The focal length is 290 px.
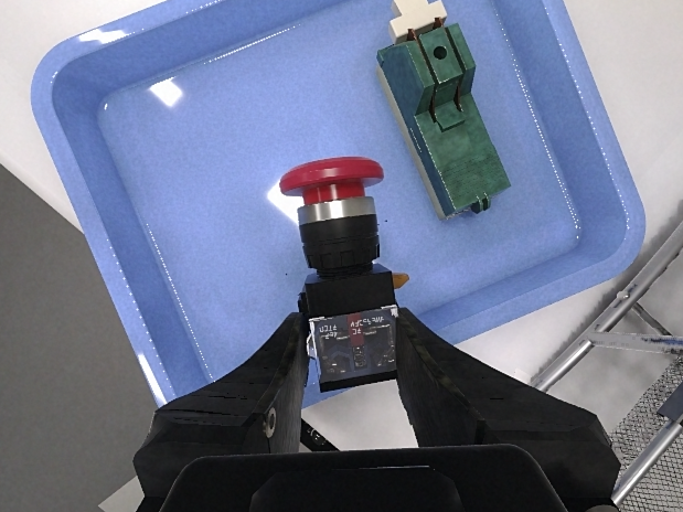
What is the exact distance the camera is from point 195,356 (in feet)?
0.66

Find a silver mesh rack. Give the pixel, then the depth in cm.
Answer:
(678, 409), 13.8 cm

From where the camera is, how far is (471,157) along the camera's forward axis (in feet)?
0.58

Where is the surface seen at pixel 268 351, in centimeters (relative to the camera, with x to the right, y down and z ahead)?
(-2.2, 2.8, 8.8)

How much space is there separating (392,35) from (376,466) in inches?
8.04

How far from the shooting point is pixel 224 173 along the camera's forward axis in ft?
0.67

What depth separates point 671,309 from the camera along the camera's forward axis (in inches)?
8.41

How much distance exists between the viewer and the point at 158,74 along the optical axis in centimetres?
20.2

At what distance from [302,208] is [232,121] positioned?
0.471 ft

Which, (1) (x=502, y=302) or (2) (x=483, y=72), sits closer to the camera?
(1) (x=502, y=302)

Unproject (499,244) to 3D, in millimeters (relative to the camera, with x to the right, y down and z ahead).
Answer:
(112, -8, 208)

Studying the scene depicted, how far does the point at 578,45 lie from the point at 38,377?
149.4 cm

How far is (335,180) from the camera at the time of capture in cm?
9.1

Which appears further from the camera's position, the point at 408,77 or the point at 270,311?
the point at 270,311

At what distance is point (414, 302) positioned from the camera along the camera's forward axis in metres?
0.21

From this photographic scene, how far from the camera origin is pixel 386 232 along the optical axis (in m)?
0.21

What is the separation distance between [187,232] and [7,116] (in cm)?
14.7
